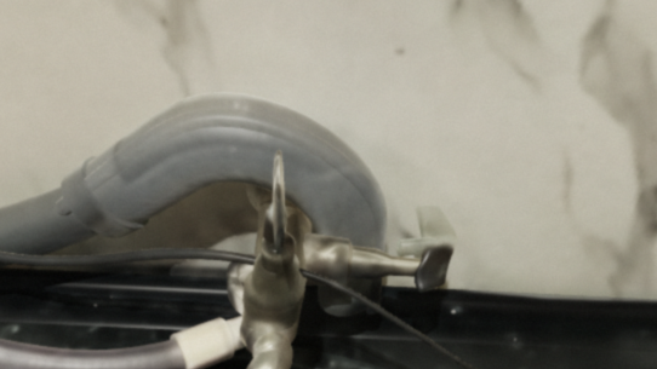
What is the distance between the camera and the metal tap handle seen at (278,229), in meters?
0.255 metres

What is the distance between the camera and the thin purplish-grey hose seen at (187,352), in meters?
0.352 metres

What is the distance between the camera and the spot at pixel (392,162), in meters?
0.388 metres

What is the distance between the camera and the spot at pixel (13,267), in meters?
0.427 metres

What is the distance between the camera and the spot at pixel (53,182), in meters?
0.394 metres

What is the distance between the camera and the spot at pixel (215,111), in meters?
0.332 metres

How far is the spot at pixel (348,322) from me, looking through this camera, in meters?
0.429 metres

